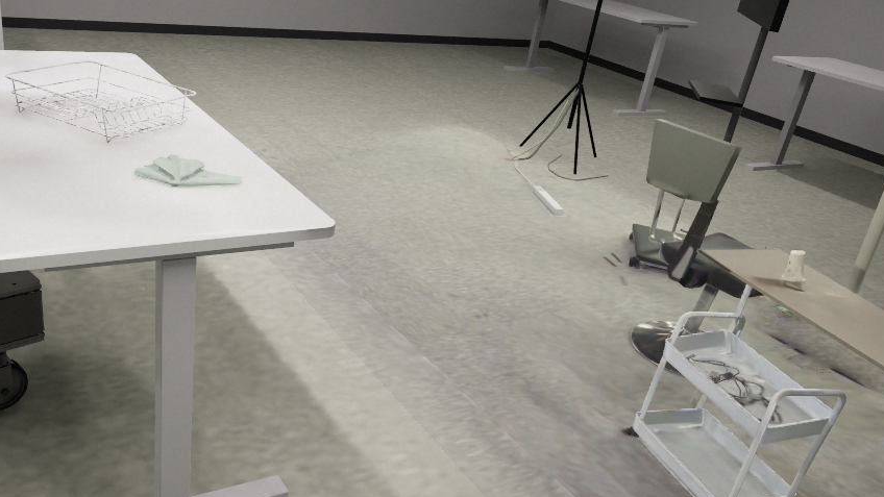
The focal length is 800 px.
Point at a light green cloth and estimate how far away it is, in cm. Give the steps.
Pixel: (166, 169)
Opposite edges: (151, 164), (235, 184)
Span in the image = sqrt((235 - 151)**2 + (184 - 164)**2) = 86 px
Real span ~ 21.2 cm
Distance from the camera = focal length * real span / span in the image = 800 * 21.2 / 86 = 197.2 cm
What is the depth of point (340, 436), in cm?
231.3
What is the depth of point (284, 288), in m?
3.08
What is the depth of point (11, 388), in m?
2.15
